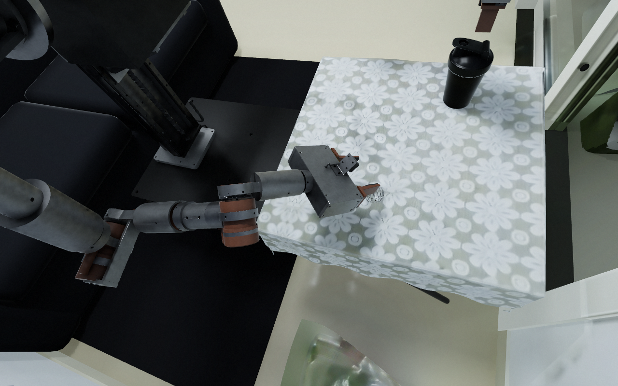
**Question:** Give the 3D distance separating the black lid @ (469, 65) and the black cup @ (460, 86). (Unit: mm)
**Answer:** 58 millimetres

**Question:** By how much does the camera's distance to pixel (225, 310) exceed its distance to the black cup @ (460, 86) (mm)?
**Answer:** 489 millimetres

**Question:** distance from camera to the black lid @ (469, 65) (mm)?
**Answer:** 652 millimetres

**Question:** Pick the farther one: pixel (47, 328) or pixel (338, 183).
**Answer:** pixel (47, 328)

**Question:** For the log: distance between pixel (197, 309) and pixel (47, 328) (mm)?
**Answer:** 517 millimetres

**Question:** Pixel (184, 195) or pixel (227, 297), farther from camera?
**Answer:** pixel (227, 297)

